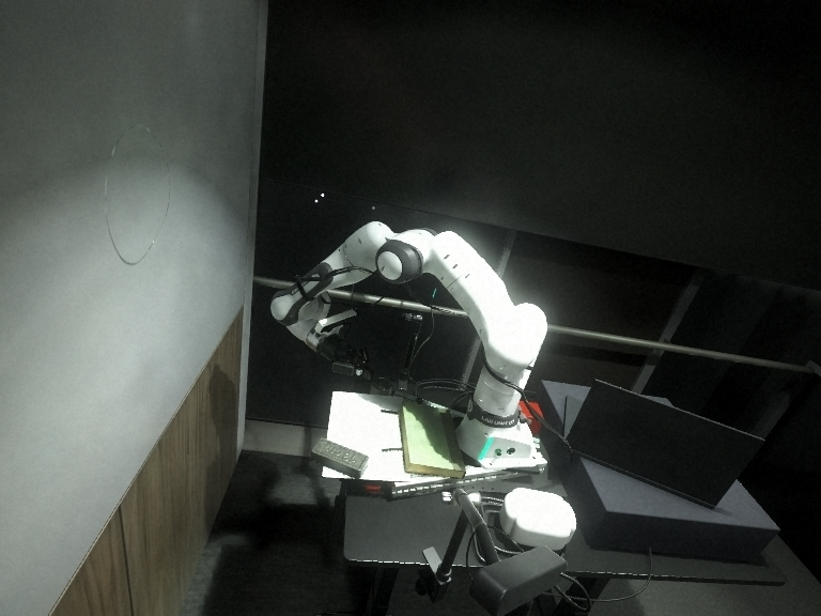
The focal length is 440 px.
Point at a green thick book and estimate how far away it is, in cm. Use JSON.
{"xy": [422, 443], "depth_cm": 107.0}
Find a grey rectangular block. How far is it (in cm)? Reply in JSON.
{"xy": [338, 461], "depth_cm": 97.7}
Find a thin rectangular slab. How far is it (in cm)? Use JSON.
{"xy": [353, 420], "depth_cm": 114.1}
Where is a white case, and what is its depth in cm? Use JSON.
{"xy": [535, 517], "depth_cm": 93.8}
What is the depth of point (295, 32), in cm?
147.0
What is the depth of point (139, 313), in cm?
85.7
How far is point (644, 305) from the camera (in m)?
2.177
